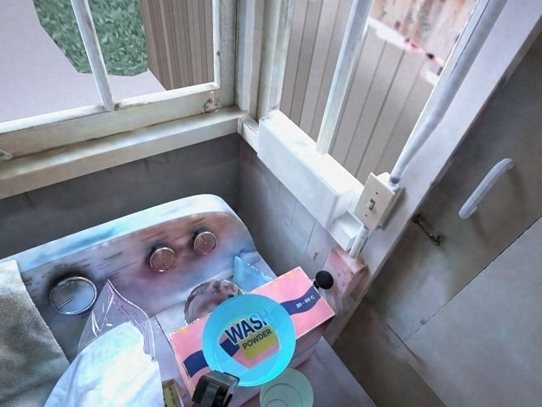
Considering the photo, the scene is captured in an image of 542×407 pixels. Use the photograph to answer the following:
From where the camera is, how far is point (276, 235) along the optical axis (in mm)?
1033

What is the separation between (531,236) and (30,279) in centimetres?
75.3

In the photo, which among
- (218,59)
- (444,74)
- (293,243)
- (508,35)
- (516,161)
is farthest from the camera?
(293,243)

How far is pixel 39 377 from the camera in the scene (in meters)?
0.60

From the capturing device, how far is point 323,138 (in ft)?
2.30

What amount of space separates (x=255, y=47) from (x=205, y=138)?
0.825ft

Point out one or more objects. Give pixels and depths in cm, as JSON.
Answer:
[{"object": "start knob", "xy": [205, 246], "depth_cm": 69.7}, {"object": "blue bowl", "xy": [282, 328], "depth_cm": 46.4}, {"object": "temperature knob", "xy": [165, 255], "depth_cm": 65.9}]

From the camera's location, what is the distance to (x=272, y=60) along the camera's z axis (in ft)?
2.46

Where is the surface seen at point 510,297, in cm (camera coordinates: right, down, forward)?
(36.4, 14.2, 46.7)

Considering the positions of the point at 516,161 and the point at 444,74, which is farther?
the point at 444,74

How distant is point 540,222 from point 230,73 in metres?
0.73

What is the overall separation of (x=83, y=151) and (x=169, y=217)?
0.25 meters

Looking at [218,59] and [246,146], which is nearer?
[218,59]

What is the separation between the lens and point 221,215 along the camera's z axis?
2.380 feet

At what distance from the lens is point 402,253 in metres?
0.63

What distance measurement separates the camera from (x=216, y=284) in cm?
71.0

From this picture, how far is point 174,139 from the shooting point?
839 millimetres

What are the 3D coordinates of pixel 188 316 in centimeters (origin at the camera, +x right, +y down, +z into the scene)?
(-16.2, 22.6, 67.4)
